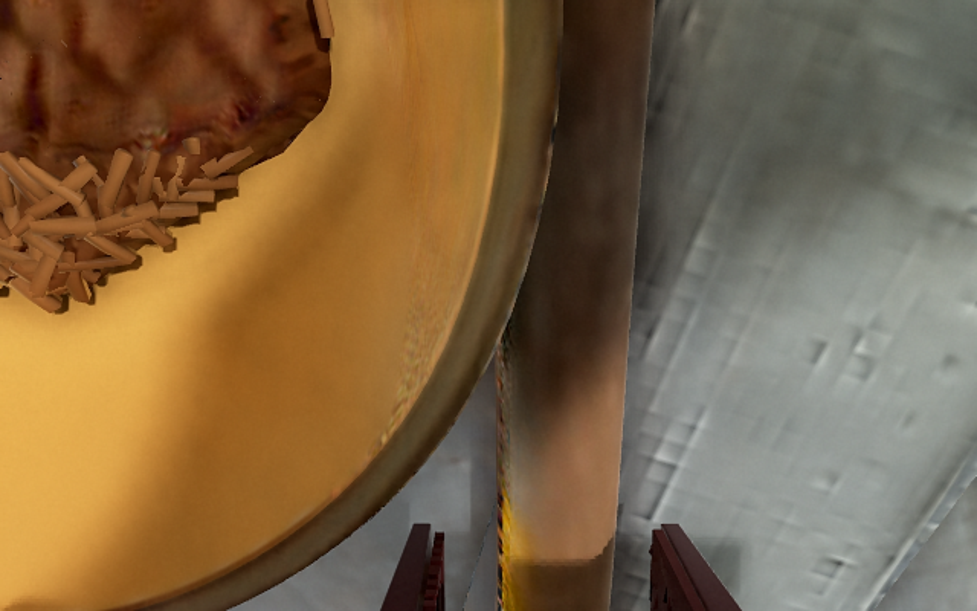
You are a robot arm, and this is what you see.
closest to end effector among the point at <681, 381> and the point at <857, 405>:
point at <681, 381>
left or right from the fingertips to the point at <803, 452>:
right
vertical error from the gripper's centerline to the point at <803, 452>, wrist view (mm):
21 up
gripper approach distance the point at <803, 452> (mm):
19
